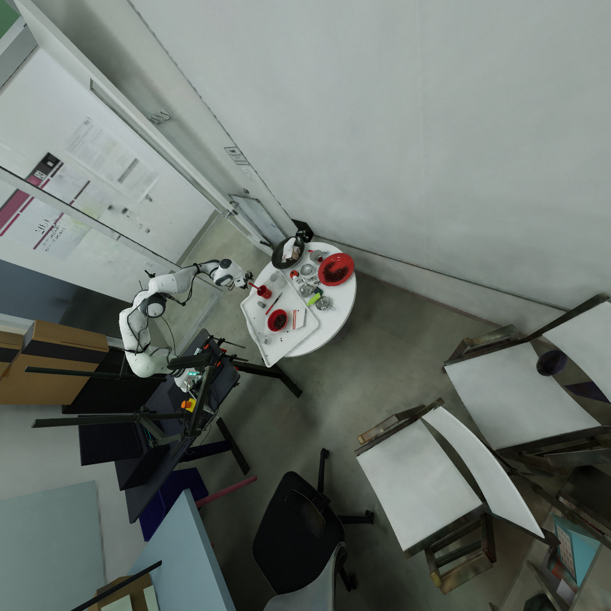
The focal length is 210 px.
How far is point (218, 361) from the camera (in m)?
1.366
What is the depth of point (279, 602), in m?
1.021
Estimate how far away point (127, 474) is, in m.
1.193
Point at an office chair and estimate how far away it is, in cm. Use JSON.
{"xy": [291, 517], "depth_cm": 125.6}
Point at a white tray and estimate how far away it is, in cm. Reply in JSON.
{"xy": [275, 351], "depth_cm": 142.4}
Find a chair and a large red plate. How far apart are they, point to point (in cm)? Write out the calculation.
Chair: at (487, 392), depth ≈ 110.2 cm
Large red plate: at (344, 258), depth ≈ 143.9 cm
Offset in the image plane ≈ 103.1 cm
Depth offset = 143.9 - 110.2 = 33.7 cm
Distance = √(offset in the image plane² + depth offset²) = √(103.1² + 33.7²) = 108.5 cm
